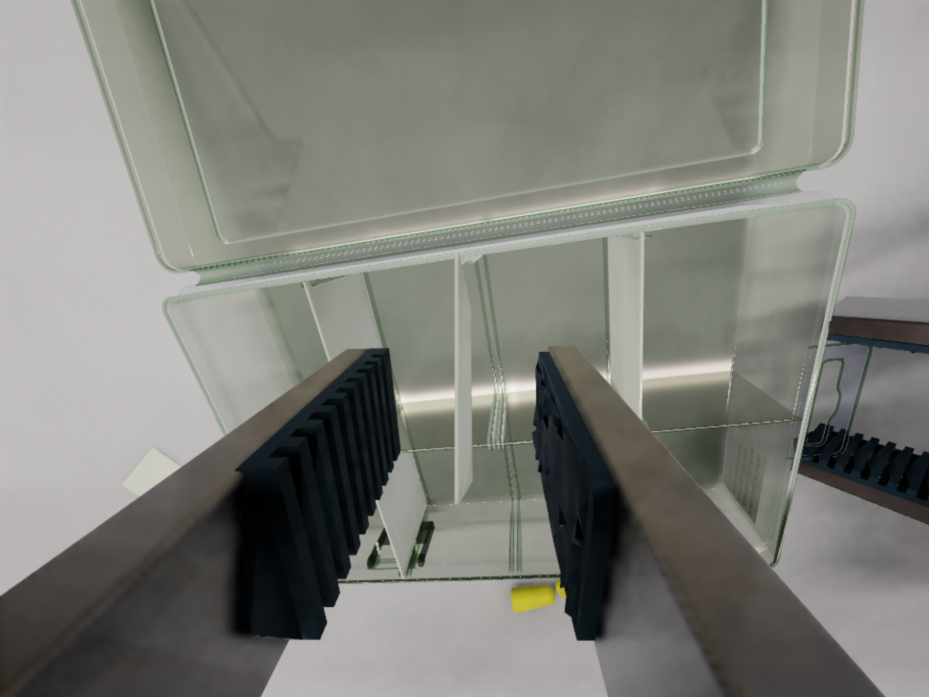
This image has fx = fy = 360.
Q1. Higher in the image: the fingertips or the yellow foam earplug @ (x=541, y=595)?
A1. The fingertips.

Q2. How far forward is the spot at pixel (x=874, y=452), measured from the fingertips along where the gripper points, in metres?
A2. Approximately 0.037 metres.

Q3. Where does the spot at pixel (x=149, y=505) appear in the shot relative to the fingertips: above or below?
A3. Below.

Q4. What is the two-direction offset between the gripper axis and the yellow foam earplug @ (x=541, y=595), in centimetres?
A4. Right: 3.4 centimetres; down: 15.7 centimetres.

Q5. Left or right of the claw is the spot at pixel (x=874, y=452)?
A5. Right.

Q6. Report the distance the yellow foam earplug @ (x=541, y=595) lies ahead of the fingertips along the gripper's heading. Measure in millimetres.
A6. Approximately 77 millimetres.

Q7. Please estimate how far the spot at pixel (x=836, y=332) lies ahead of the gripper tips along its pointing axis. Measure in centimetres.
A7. Approximately 3.5 centimetres.

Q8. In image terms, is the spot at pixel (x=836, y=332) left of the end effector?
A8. No.

